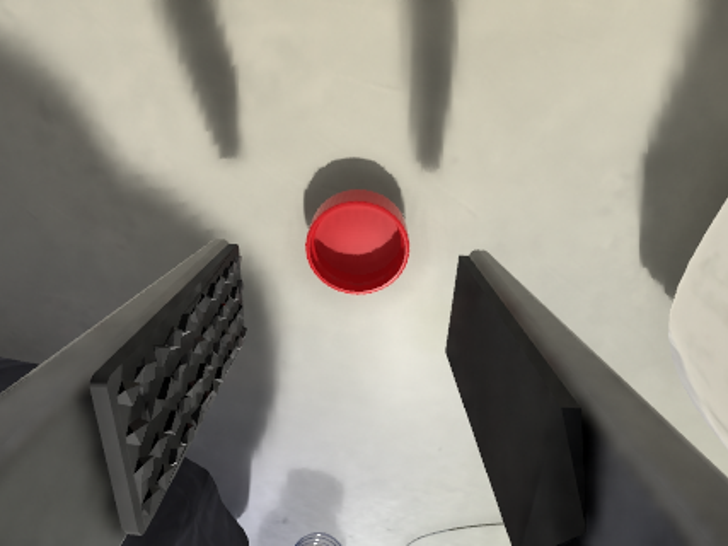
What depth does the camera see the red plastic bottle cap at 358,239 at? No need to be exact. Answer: It's about 13 cm away.
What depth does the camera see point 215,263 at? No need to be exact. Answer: It's about 7 cm away.
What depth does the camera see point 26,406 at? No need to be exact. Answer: It's about 4 cm away.
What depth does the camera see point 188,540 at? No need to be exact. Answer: It's about 14 cm away.
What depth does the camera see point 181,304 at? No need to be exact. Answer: It's about 6 cm away.
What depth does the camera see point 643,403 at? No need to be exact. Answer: It's about 4 cm away.
